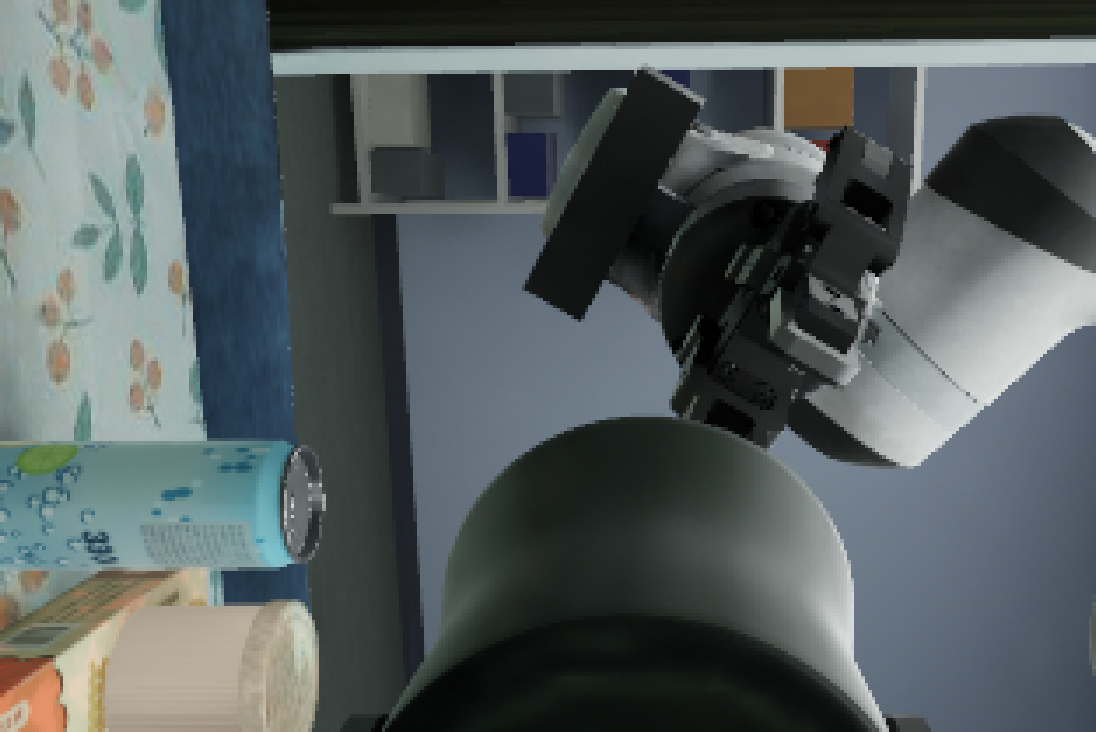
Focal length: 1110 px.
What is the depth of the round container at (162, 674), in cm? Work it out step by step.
Physical span: about 6.1 cm
Opposite edges: (105, 684), (238, 684)
Apparent span = 238 - 105 = 133 px
Depth = focal length * physical span / apparent span = 1110 * 6.1 / 133 = 50.9 cm
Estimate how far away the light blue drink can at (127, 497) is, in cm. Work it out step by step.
Physical span: about 5.5 cm
Opposite edges: (127, 441), (127, 570)
Apparent span = 570 - 441 = 129 px
Depth = focal length * physical span / apparent span = 1110 * 5.5 / 129 = 47.3 cm
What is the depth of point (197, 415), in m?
0.72
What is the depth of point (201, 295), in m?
0.74
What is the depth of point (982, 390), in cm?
50.6
